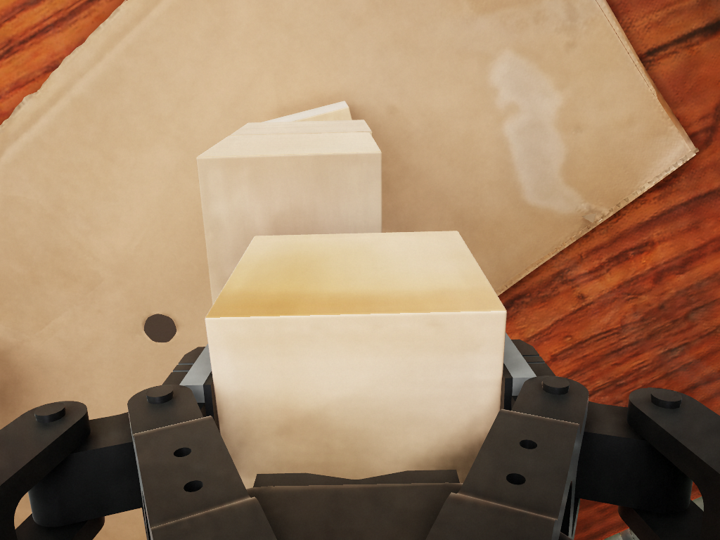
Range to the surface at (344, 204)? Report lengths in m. I'd estimate 0.189 metres.
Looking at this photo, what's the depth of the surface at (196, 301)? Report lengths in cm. It's roughly 38.9 centimetres from the lens.
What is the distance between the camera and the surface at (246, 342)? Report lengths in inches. 4.6 inches.
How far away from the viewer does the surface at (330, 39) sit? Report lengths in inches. Looks like 13.3 inches.
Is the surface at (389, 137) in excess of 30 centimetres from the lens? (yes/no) yes
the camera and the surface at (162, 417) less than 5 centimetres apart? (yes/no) no
